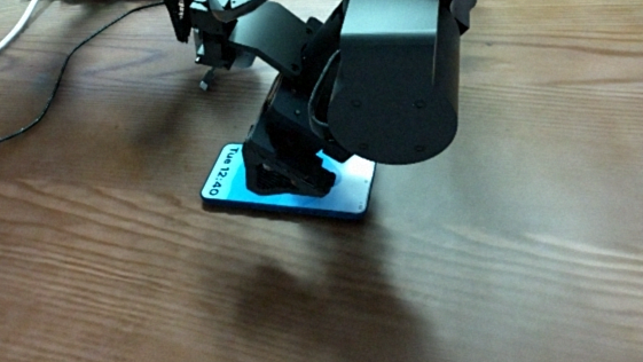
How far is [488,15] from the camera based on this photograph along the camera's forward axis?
0.549m

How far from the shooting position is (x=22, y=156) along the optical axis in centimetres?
50.6

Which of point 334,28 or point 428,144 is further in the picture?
point 334,28

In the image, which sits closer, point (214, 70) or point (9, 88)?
point (214, 70)

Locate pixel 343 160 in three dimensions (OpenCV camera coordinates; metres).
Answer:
(0.014, -0.014, 0.301)

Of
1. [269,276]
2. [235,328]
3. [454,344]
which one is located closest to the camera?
[454,344]

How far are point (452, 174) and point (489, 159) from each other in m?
0.038

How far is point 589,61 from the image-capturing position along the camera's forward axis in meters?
0.472

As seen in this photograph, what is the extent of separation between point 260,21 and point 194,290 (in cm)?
21.8

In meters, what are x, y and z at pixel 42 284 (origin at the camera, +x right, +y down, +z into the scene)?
(-0.247, 0.092, 0.390)

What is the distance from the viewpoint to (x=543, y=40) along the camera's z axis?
1.654ft

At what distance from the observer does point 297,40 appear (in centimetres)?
30.2

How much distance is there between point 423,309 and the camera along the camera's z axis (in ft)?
1.084

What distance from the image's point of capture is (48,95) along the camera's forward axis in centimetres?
57.8

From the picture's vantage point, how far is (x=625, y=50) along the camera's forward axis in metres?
0.475

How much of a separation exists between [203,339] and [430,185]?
0.748 feet

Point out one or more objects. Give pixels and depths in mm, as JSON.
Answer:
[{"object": "white cord", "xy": [31, 6], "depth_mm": 717}]

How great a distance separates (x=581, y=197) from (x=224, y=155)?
321 millimetres
